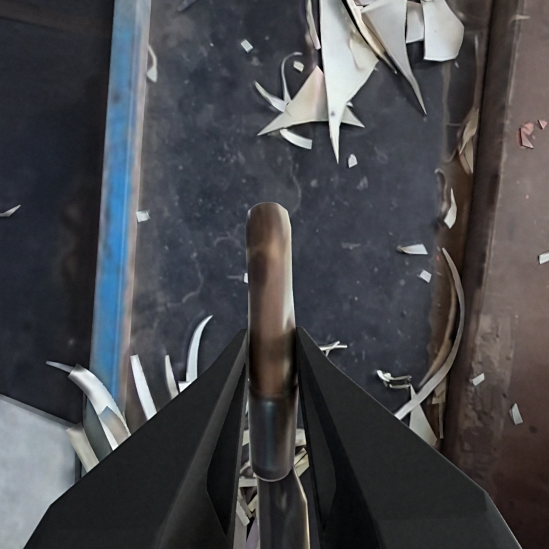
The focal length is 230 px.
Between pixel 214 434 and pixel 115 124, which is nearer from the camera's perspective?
pixel 214 434

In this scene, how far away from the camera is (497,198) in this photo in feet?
0.738

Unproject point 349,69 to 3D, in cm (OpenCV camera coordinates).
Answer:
(8.2, -22.4, 25.2)

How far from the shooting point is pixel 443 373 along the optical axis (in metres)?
0.237

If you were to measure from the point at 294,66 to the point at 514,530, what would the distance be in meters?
0.517

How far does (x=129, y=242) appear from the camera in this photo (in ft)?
0.793

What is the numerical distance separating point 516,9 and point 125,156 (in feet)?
1.372

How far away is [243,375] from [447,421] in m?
0.265

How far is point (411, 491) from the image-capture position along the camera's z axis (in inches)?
1.36

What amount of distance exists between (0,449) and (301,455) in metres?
0.313

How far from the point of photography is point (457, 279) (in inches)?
9.65

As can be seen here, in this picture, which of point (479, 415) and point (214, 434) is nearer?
point (214, 434)

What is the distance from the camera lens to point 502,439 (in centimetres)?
22.0

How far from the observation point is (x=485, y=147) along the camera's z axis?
24.3 centimetres

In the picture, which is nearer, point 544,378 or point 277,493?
point 277,493

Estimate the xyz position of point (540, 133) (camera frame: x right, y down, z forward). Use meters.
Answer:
(0.261, -0.138, 0.226)

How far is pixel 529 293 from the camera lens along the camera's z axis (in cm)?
22.2
